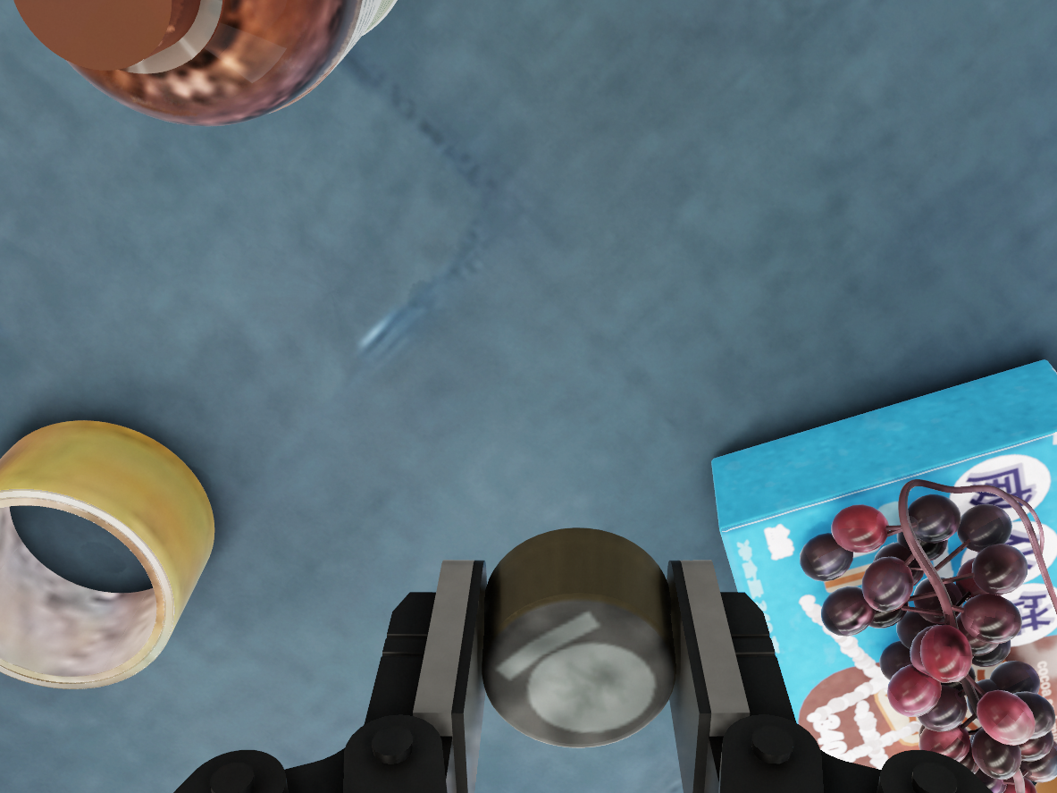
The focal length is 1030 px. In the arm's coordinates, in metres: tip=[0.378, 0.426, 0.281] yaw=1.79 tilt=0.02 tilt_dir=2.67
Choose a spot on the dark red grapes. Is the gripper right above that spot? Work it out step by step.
Dark red grapes: pixel (1028, 746)
Where the gripper would land: (559, 224)
Error right in the image ~ 0.179 m
Error up in the image ~ -0.182 m
Image right, in the arm's axes = (cos(yaw), sin(yaw)) = (cos(1.79), sin(1.79)) = (-0.217, 0.976)
Image up, in the arm's axes = (-sin(yaw), cos(yaw)) = (-0.976, -0.217)
Move = error right * image right + error up * image up = 0.179 * (-0.217, 0.976) + (-0.182) * (-0.976, -0.217) = (0.139, 0.214) m
Goal = tip + move = (0.378, 0.426) + (0.139, 0.214) = (0.517, 0.640) m
Distance to move = sqrt(0.139**2 + 0.214**2) = 0.255 m
Lined up (within 0.02 m)? 0.255 >= 0.02, so no
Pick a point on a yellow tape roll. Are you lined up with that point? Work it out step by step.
Yellow tape roll: pixel (110, 493)
Where the gripper would land: (559, 224)
Error right in the image ~ -0.163 m
Error up in the image ~ -0.087 m
Image right, in the arm's axes = (cos(yaw), sin(yaw)) = (cos(1.79), sin(1.79)) = (-0.217, 0.976)
Image up, in the arm's axes = (-sin(yaw), cos(yaw)) = (-0.976, -0.217)
Move = error right * image right + error up * image up = -0.163 * (-0.217, 0.976) + (-0.087) * (-0.976, -0.217) = (0.120, -0.140) m
Goal = tip + move = (0.378, 0.426) + (0.120, -0.140) = (0.498, 0.286) m
Distance to move = sqrt(0.120**2 + (-0.140)**2) = 0.184 m
Lined up (within 0.02 m)? 0.184 >= 0.02, so no
